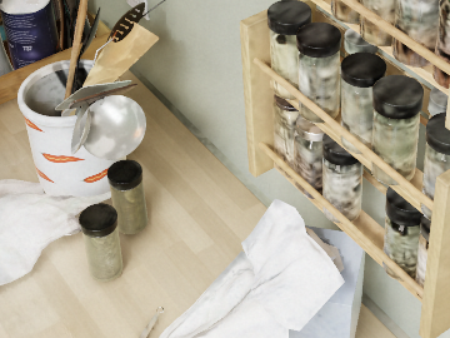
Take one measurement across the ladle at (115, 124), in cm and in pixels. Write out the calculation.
Physical size ≈ 8.9 cm
Opposite edges: (110, 160), (120, 95)
Size in pixels = sqrt((120 - 110)^2 + (160 - 95)^2) = 66 px
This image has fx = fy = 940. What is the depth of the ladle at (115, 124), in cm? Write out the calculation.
Depth = focal length * physical size / size in pixels = 940 * 8.9 / 66 = 126.8 cm
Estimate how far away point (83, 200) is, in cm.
134.9
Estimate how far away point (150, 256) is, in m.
1.320
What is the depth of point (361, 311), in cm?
124.0
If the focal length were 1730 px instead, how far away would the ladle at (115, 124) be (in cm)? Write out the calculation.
Depth = focal length * physical size / size in pixels = 1730 * 8.9 / 66 = 233.3 cm
